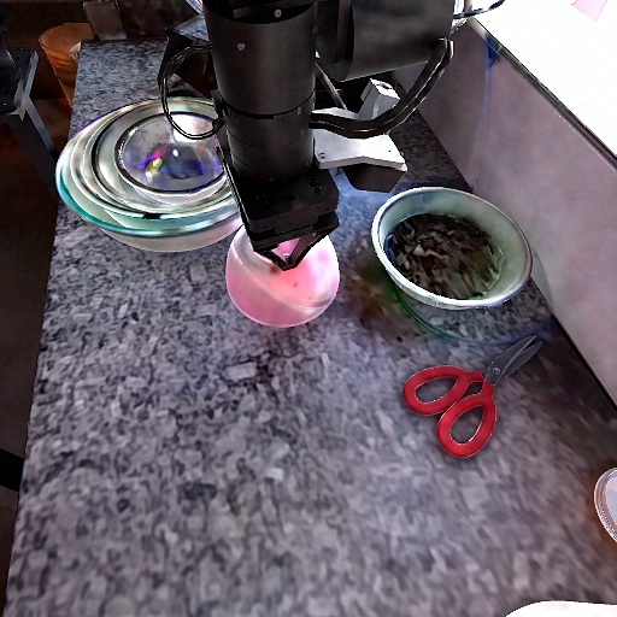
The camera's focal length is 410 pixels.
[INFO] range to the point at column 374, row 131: 230 millimetres
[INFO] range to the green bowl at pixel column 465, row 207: 536 millimetres
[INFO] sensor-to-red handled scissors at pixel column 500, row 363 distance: 447 millimetres
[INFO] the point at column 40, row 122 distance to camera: 778 millimetres
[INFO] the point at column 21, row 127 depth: 748 millimetres
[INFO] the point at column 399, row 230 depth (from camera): 520 millimetres
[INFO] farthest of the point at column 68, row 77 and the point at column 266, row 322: The point at column 68, row 77
